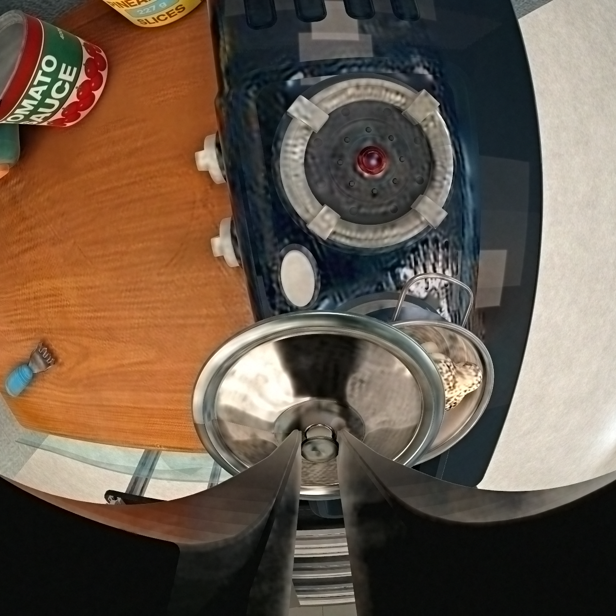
### Do you think the spot at (518, 147) or the fork near (13, 382) is closer to the camera? Reply in plain English.
From the camera's viewpoint, the closer of the spot at (518, 147) and the fork near (13, 382) is the spot at (518, 147).

### What's the camera's distance to the spot at (262, 141), in centimetres? Reply in plain English.
The depth of the spot at (262, 141) is 12.5 cm.

### In terms of depth, which comes first from the camera: the spot at (158, 262) or the spot at (351, 536)? Reply in plain English.
The spot at (158, 262) and the spot at (351, 536) differ in depth, and the closer of them is the spot at (351, 536).

### So how far away from us is the spot at (391, 592) in this picture, in centimetres? Reply in plain English.
Looking through the camera, the spot at (391, 592) is about 3.4 cm away.

### In this picture, how far from the camera is the spot at (221, 19), in centimetres? Reply in plain English.
In camera coordinates, the spot at (221, 19) has a depth of 9.6 cm.

### Give the depth of the spot at (434, 284) relative to the camera. In centimetres, please. Reply in plain English.
The estimated depth of the spot at (434, 284) from the camera is 15.5 cm.

### How far from the fork near (13, 382) is the spot at (158, 262), in centimetres? Reply in plain English.
The spot at (158, 262) and the fork near (13, 382) are 24.7 cm apart.

### Find the distance between the spot at (221, 19) and the spot at (518, 147). In centimetres, please. Reply in plain English.
The spot at (518, 147) lies at a distance from the spot at (221, 19) of about 16.4 cm.

